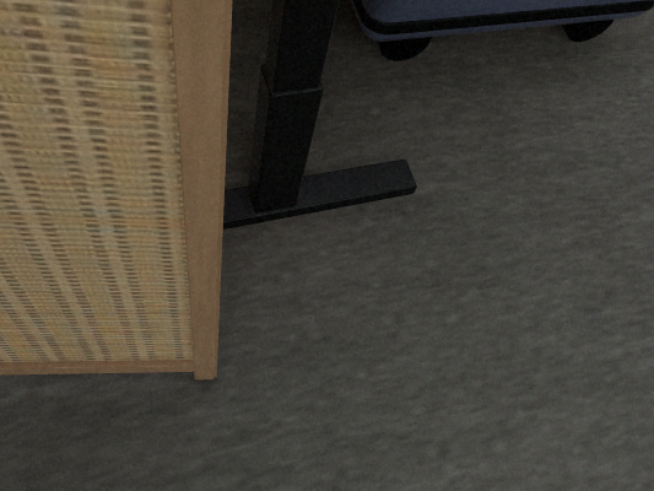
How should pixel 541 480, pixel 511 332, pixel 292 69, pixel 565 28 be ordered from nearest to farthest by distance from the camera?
1. pixel 292 69
2. pixel 541 480
3. pixel 511 332
4. pixel 565 28

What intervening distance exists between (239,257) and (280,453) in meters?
0.35

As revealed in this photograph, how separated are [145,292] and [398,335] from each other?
541 millimetres

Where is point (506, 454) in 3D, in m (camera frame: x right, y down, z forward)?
(0.307, 0.359, 1.141)

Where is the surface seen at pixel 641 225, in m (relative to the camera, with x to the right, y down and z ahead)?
(0.668, -0.043, 1.408)

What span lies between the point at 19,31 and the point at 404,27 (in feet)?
3.36

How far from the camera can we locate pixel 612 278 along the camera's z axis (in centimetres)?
133.7

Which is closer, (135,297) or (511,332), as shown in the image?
(135,297)

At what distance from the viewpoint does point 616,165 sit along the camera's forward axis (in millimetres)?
1471

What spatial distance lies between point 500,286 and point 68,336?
778mm

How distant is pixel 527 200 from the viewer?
1.39 m

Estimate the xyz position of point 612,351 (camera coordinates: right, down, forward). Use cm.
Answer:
(54.5, 20.2, 126.2)

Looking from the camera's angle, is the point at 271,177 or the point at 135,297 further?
the point at 271,177

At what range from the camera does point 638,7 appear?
149.2cm

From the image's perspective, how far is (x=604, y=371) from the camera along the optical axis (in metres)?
1.24

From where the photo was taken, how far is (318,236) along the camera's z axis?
1.27 m

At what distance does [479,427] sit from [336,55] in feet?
2.75

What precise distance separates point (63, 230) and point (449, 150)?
93.5cm

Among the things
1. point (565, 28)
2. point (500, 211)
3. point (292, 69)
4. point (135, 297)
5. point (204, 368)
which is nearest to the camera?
point (135, 297)

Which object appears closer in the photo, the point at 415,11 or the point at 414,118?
the point at 415,11

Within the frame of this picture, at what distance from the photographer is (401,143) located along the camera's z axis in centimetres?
140.2

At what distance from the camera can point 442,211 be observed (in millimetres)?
1342

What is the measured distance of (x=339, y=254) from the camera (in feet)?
4.14
